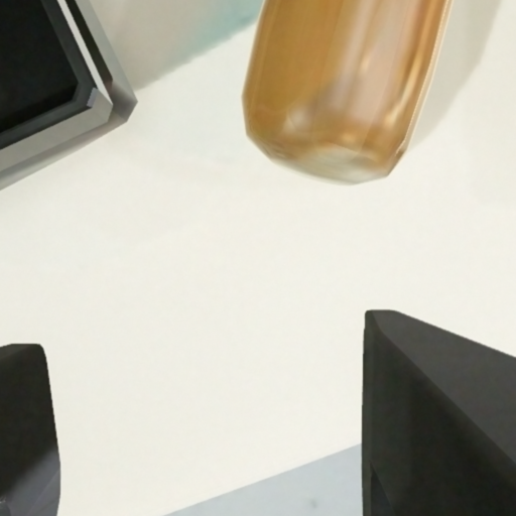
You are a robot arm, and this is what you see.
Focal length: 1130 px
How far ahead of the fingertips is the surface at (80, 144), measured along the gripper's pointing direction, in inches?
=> 3.2 in
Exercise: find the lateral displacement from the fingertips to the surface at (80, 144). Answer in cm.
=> 2.6 cm to the left
